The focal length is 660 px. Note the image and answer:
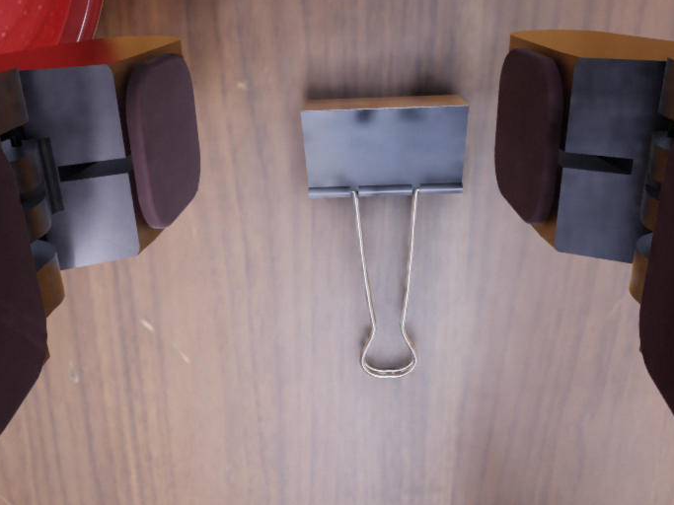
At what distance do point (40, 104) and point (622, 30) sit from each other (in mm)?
184

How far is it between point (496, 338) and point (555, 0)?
0.12 metres

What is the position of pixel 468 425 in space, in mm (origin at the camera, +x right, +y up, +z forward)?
(50, -66, 251)

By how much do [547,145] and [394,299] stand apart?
0.14 metres

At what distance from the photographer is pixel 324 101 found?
21.8 centimetres

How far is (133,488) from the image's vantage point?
0.26 m

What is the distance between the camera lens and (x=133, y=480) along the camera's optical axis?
0.860ft

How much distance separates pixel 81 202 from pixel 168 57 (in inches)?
1.30

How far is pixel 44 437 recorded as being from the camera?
259 mm

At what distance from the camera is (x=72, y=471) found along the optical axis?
0.860 ft

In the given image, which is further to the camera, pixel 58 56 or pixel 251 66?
pixel 251 66

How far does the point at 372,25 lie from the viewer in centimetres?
21.5

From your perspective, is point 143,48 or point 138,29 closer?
point 143,48

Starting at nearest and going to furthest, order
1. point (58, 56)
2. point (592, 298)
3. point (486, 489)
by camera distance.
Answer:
point (58, 56) < point (592, 298) < point (486, 489)

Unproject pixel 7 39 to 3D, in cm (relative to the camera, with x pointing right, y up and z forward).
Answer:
(-10.9, 7.0, 22.0)

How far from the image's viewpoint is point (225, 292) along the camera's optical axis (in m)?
0.24

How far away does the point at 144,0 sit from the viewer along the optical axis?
0.22 metres
